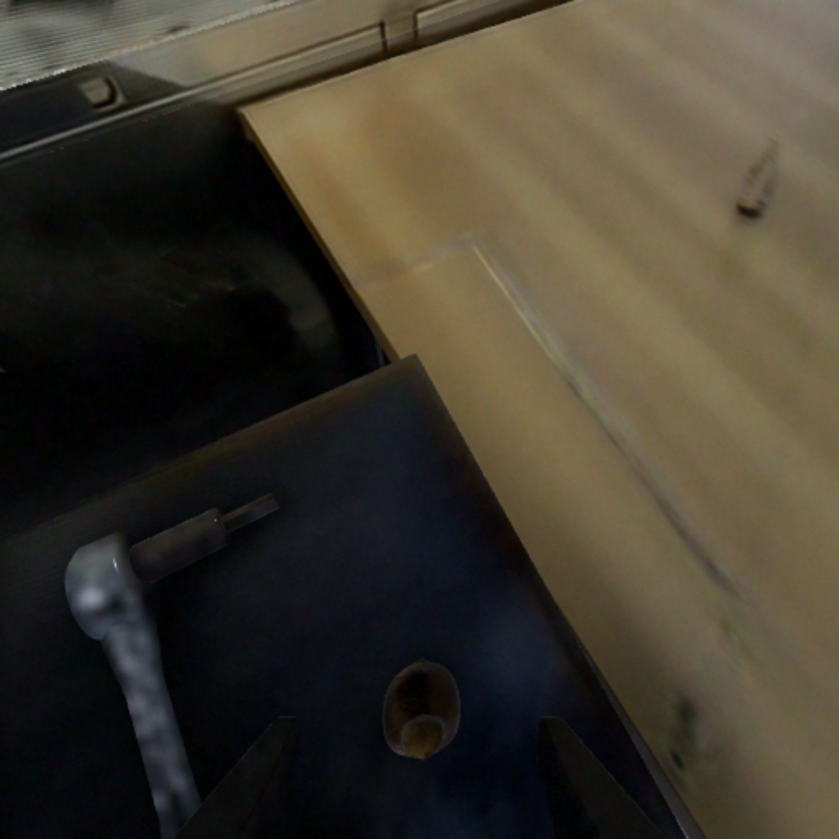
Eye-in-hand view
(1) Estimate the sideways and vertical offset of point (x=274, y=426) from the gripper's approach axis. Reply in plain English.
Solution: To center point (x=274, y=426) on the tool axis, the gripper moves 5.2 cm left and 5.3 cm up.
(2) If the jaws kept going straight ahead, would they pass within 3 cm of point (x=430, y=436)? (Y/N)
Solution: N
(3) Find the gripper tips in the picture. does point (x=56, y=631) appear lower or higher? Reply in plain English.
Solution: In the picture, point (x=56, y=631) appears higher than the gripper tips.
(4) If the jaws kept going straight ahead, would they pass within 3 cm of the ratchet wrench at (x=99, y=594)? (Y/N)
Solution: N
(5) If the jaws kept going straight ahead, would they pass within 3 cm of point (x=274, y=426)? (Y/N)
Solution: N
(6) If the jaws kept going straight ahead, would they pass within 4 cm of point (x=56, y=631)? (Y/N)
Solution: N
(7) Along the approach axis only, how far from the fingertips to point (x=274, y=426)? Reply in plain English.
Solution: The forward distance from the fingertips along the gripper's pointing direction to point (x=274, y=426) is 6.8 cm.
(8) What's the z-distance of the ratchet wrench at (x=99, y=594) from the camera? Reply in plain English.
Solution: The picture puts the ratchet wrench at (x=99, y=594) at a depth of 9.5 cm.
